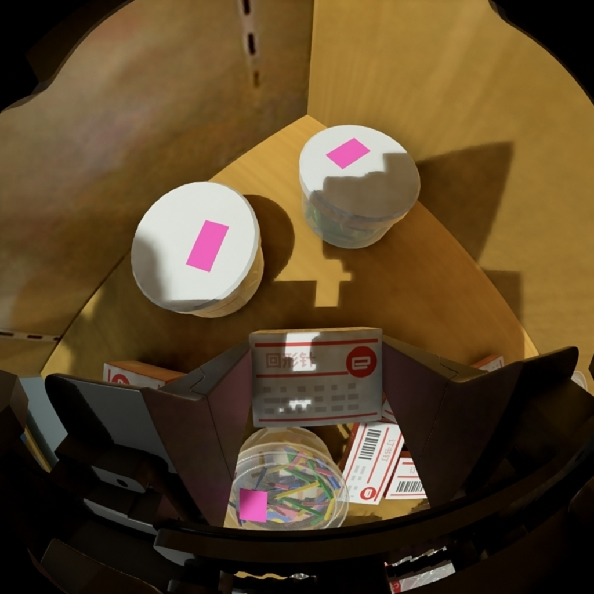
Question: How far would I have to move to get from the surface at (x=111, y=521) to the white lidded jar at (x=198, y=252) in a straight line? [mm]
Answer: ~92 millimeters.

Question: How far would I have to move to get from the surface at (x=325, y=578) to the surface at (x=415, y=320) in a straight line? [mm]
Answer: ~132 millimeters.

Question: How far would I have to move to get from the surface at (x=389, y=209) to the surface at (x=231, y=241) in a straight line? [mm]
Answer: ~67 millimeters.

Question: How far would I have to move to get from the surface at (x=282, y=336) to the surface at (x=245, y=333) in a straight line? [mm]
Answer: ~43 millimeters.

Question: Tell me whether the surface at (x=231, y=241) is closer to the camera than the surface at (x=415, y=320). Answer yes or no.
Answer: Yes.

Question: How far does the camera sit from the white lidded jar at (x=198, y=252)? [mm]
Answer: ~96 millimeters.

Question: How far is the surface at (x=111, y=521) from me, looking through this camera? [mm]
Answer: ~26 millimeters.

